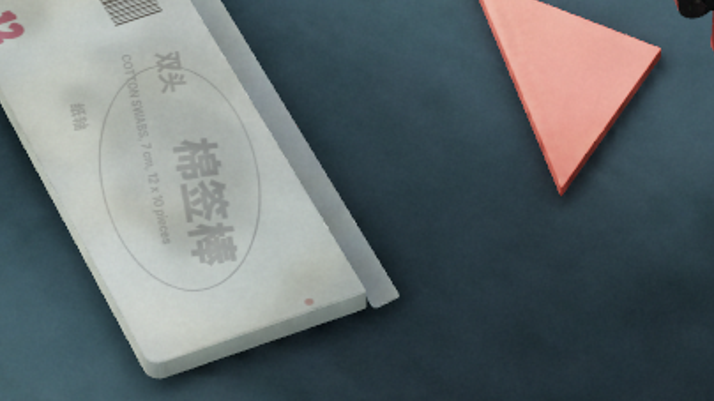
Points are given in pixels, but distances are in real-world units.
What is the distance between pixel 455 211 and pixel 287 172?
0.056m

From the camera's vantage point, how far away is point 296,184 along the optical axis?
4.182ft

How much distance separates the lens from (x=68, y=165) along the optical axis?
128.2 cm

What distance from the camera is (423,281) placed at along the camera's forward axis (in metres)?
1.259

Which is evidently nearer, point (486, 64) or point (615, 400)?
point (615, 400)

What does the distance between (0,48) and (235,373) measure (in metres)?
0.156

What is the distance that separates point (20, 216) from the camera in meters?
1.281

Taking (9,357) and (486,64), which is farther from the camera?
(486,64)

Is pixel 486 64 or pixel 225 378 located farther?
pixel 486 64

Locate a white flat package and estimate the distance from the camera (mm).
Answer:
[239, 223], 1264 mm

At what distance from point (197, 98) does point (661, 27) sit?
0.160 meters

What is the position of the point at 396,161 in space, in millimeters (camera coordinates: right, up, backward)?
(13, 13, -1294)

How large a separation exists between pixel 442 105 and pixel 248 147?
0.070m

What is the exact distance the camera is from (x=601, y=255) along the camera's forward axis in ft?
4.150

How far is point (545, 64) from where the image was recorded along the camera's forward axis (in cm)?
131.4

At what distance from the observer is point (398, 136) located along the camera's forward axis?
1301mm

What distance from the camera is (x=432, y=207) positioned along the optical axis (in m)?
1.280

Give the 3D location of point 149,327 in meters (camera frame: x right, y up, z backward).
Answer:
(-0.065, -0.040, -1.236)
